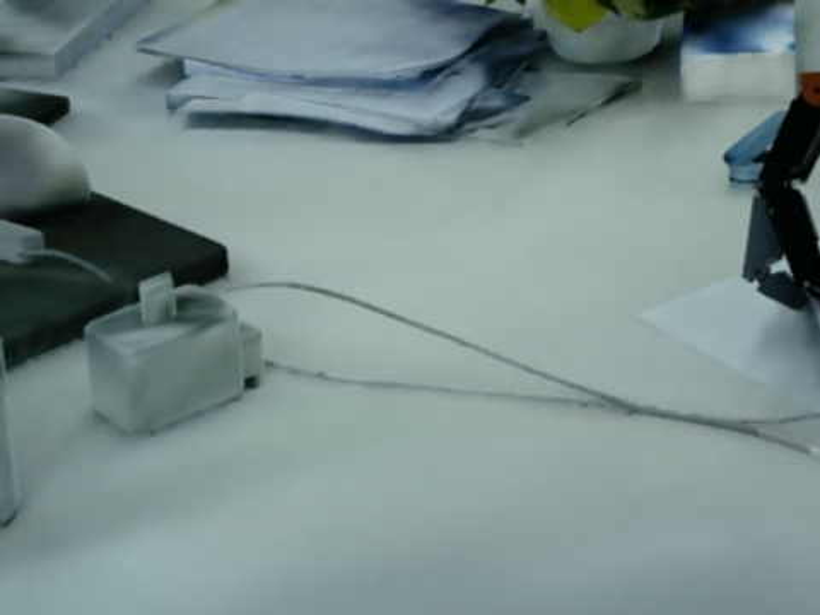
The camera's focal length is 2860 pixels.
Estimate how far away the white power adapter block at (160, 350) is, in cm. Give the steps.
True span ≈ 11.4 cm
Opposite edges: (89, 380), (237, 318)
Span in pixels = √((237 - 89)² + (380 - 318)²) = 160 px
Distance = focal length × true span / span in pixels = 2860 × 11.4 / 160 = 203.8 cm
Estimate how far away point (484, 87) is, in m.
2.531
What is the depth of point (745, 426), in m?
1.988
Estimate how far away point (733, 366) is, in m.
2.083
